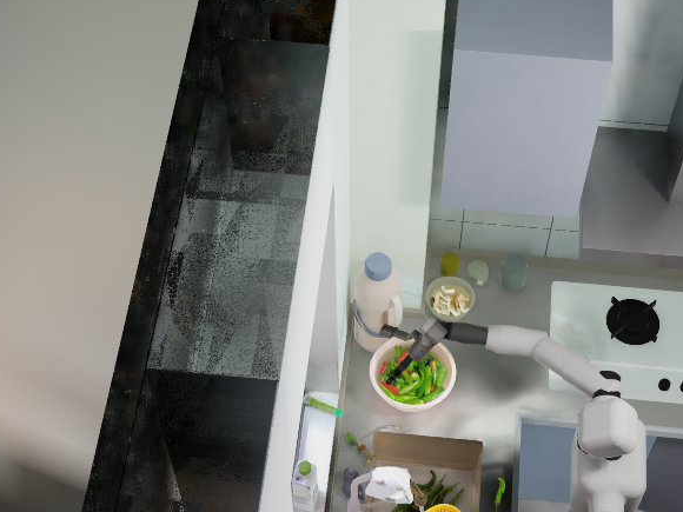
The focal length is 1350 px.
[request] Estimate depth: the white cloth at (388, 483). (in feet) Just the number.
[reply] 13.0
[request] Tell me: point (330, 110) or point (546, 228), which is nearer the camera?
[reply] point (330, 110)
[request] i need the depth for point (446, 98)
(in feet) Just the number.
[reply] 13.4
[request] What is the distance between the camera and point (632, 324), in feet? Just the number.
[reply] 15.2
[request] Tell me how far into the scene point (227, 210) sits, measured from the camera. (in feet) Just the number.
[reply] 11.2
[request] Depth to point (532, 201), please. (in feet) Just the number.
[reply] 12.9
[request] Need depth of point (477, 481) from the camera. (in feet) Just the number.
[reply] 14.6
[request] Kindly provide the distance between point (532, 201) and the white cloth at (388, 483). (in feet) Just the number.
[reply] 3.0
